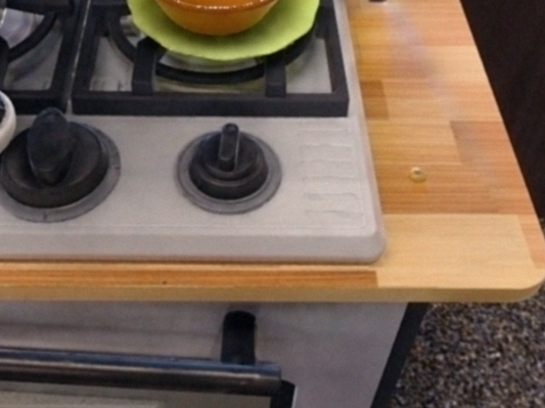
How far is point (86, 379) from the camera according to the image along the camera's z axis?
0.346 meters

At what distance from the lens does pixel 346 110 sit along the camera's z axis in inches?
14.21

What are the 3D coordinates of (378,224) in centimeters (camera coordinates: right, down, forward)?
(4.6, 0.8, 32.9)

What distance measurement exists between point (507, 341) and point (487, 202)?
605 mm

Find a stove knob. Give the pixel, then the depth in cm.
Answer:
(34, 157), 30.9 cm

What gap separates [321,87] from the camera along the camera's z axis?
1.233 ft

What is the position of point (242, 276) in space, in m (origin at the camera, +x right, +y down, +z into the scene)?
(-0.013, 0.030, 0.321)

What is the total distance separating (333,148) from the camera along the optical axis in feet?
1.153

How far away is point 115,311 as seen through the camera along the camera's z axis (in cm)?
36.7

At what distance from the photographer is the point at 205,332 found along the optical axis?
379 mm

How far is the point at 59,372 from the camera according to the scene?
13.62 inches

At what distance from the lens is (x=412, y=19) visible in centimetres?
43.2
